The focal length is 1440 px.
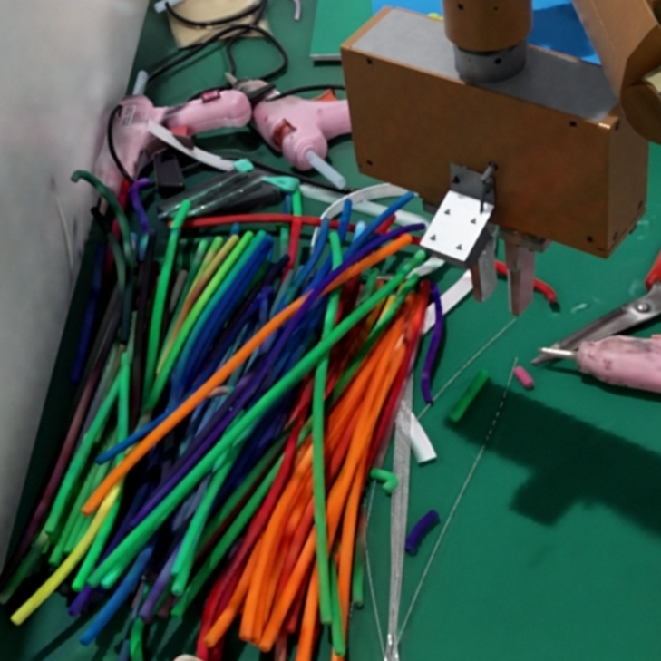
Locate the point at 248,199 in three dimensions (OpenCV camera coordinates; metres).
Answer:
(-0.059, -0.095, 1.052)

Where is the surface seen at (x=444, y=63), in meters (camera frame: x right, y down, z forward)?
(0.057, -0.133, 0.720)

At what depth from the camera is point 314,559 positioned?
82.7 centimetres

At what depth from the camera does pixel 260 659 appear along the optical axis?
0.782 m

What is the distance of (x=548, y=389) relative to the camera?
904 mm

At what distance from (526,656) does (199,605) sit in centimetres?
18.6

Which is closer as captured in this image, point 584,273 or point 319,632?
point 319,632

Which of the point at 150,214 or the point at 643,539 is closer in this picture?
the point at 643,539

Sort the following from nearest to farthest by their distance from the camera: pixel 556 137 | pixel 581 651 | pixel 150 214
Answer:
1. pixel 556 137
2. pixel 581 651
3. pixel 150 214

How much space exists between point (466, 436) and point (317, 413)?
0.098m

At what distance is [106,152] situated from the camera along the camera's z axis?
107.8 centimetres

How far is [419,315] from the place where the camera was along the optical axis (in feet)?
3.107

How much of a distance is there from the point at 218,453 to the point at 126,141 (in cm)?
35.2

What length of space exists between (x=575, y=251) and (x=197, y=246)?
26.8 cm

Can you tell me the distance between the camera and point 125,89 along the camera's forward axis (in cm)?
118.4

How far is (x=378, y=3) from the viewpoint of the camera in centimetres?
120.1

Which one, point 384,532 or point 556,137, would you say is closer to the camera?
point 556,137

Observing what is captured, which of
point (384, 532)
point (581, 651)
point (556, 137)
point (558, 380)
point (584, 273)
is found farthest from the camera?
point (584, 273)

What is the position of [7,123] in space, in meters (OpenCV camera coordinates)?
(-0.201, -0.128, 0.906)

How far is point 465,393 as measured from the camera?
90.0 cm

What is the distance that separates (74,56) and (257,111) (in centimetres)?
14.3

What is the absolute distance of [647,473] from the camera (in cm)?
84.8

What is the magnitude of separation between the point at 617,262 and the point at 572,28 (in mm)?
253
